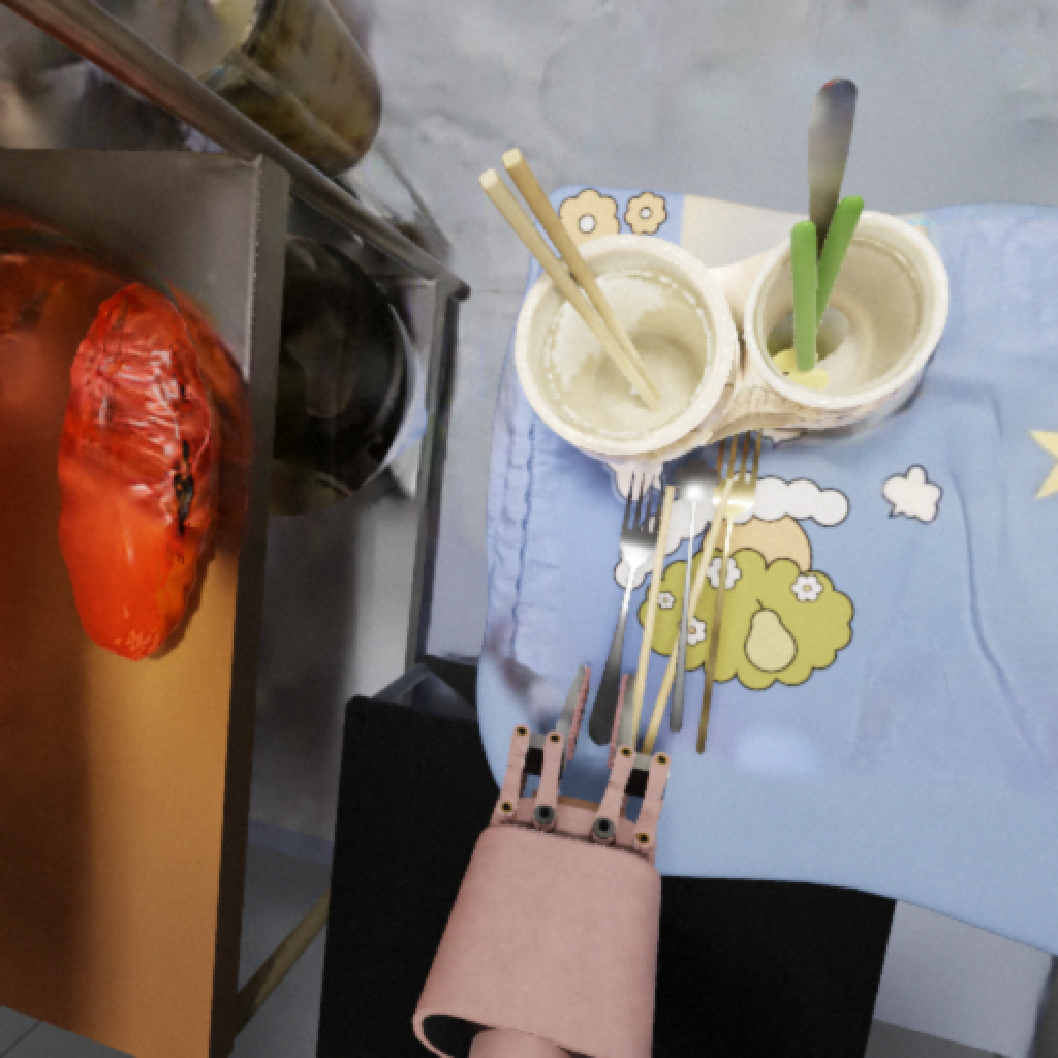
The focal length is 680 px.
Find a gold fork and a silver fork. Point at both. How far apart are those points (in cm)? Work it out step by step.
Gold fork: pixel (738, 503), depth ≈ 42.2 cm
Silver fork: pixel (635, 556), depth ≈ 44.1 cm
Difference in the image plane ≈ 7.0 cm
Depth difference = 44.1 - 42.2 = 1.9 cm
Distance = √(difference in the image plane² + depth difference²) = √(7.0² + 1.9²) = 7.3 cm
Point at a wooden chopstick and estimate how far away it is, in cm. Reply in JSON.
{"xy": [503, 205], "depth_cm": 22.6}
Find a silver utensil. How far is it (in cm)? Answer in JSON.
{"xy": [697, 488], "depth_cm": 42.8}
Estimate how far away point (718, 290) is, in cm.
26.2
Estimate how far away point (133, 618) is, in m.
0.54
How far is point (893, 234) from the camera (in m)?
0.28
